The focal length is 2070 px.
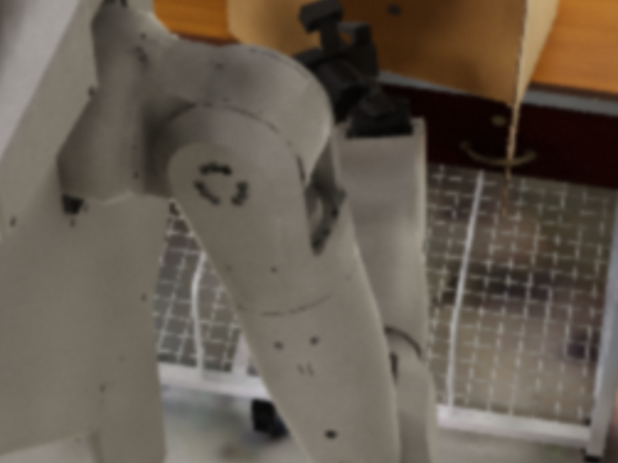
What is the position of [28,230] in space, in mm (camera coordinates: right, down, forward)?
(-209, -1, 1550)

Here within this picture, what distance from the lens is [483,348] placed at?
3.361m

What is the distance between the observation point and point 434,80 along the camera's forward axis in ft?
8.256

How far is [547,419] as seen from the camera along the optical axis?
128.98 inches

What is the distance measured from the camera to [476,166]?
267.4cm

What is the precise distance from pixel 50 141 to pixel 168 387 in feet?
6.310

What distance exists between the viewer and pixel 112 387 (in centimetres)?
189.1

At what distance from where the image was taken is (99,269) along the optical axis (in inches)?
69.29

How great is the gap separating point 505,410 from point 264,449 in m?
0.389

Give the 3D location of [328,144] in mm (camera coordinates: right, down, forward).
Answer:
(16, -69, 1637)

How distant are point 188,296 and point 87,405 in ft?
5.252

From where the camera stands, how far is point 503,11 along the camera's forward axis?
2.469 meters

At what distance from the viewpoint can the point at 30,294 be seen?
159.3 centimetres

